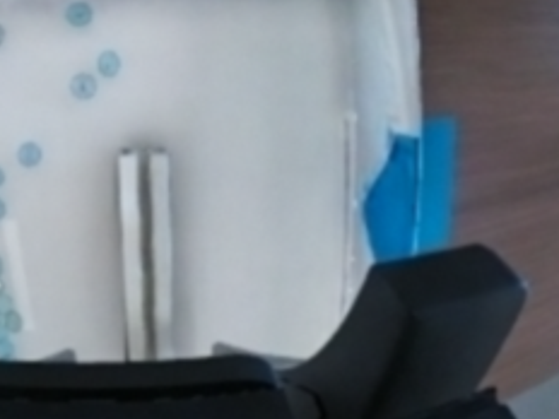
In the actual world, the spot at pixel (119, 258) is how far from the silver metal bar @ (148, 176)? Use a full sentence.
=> The distance from the spot at pixel (119, 258) to the silver metal bar @ (148, 176) is 1.9in.
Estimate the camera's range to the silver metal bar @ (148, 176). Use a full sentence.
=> From the viewpoint of this photo, the silver metal bar @ (148, 176) is 7.2in away.
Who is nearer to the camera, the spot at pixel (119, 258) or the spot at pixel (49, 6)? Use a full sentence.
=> Out of the spot at pixel (119, 258) and the spot at pixel (49, 6), closest to the camera is the spot at pixel (49, 6).
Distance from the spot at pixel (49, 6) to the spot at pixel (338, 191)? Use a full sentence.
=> The direct distance between the spot at pixel (338, 191) and the spot at pixel (49, 6) works out to 6.2in.
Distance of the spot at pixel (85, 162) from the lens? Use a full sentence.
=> Relative to the camera, the spot at pixel (85, 162) sits at a depth of 7.4in.
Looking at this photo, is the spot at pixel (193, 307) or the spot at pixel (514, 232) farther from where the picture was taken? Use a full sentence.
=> Between the spot at pixel (193, 307) and the spot at pixel (514, 232), the more distant from the lens is the spot at pixel (514, 232).
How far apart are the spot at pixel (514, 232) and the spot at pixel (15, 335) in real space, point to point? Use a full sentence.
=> Going straight from the spot at pixel (514, 232) to the spot at pixel (15, 335) covers 11.6in.
